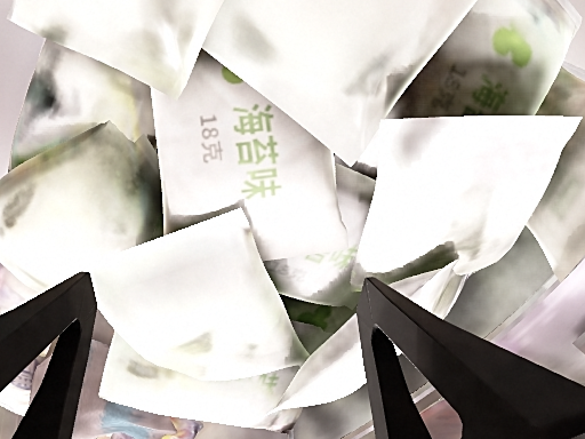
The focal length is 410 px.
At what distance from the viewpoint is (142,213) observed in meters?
0.19

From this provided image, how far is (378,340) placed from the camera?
4.31 inches

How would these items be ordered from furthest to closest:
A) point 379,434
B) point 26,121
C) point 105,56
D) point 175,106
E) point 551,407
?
point 26,121 > point 175,106 > point 105,56 > point 379,434 > point 551,407

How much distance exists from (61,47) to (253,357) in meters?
0.17

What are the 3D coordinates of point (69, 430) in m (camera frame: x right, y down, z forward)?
(-0.056, 0.057, 0.086)

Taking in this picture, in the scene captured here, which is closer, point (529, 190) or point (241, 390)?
point (529, 190)

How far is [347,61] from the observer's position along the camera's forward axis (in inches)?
4.67

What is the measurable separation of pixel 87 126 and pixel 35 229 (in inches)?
2.30

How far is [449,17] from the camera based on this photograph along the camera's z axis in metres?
0.11

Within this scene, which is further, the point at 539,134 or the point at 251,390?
the point at 251,390

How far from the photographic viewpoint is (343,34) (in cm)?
11.5

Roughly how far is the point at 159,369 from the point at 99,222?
0.08 m

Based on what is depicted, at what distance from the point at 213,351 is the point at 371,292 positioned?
95 millimetres

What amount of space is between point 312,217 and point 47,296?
0.347ft

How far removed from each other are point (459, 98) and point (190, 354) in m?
0.16

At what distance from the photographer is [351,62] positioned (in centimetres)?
11.9

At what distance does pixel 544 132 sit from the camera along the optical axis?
0.12 metres

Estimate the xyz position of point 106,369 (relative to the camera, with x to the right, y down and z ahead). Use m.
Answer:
(-0.095, 0.080, 0.188)

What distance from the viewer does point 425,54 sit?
0.12 meters

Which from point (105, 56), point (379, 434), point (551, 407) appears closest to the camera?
point (551, 407)

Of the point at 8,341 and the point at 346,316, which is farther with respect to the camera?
the point at 346,316

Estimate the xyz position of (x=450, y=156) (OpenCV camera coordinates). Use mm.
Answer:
(52, -20, 126)

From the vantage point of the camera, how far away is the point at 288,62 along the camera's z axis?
128 mm
